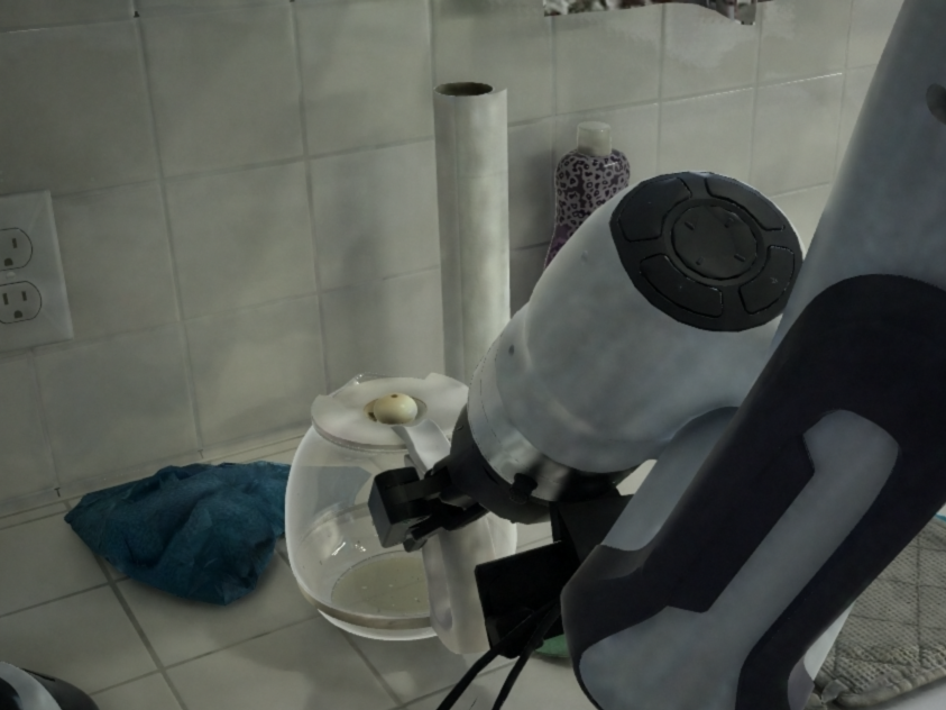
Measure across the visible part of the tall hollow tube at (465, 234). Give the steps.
Real size ≈ 5.3 cm
Edges: (440, 235), (508, 234)
Size in pixels = √((508 - 440)² + (235 - 234)²) = 68 px
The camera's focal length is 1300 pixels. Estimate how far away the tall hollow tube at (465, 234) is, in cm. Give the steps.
Distance from the camera = focal length · real size / size in pixels = 1300 · 5.3 / 68 = 101.3 cm
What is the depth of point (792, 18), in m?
1.199
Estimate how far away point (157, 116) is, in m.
0.920
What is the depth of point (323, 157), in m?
1.002
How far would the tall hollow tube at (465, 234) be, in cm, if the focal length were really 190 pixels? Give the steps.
Distance from the camera = focal length · real size / size in pixels = 190 · 5.3 / 68 = 14.8 cm
